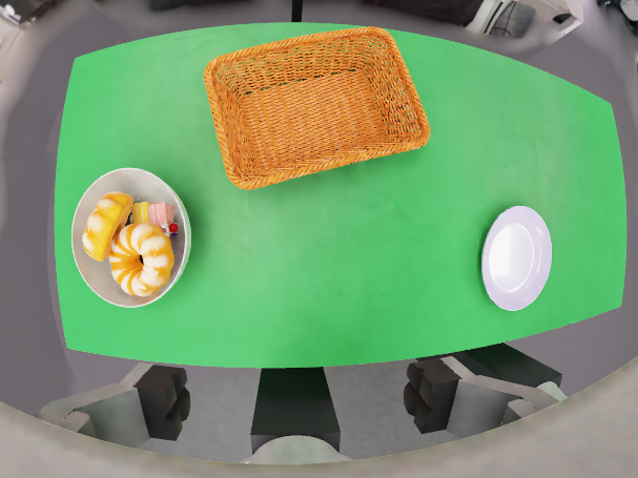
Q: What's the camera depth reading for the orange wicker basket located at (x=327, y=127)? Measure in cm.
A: 46.9 cm
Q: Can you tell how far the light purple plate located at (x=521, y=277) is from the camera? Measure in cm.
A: 52.5 cm
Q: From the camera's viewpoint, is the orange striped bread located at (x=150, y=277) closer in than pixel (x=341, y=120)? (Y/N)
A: Y
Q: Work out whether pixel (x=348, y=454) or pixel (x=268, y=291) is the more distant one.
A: pixel (x=348, y=454)
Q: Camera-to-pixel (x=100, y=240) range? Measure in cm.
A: 32.9 cm
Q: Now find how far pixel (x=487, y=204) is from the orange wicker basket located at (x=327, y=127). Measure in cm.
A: 33.3 cm
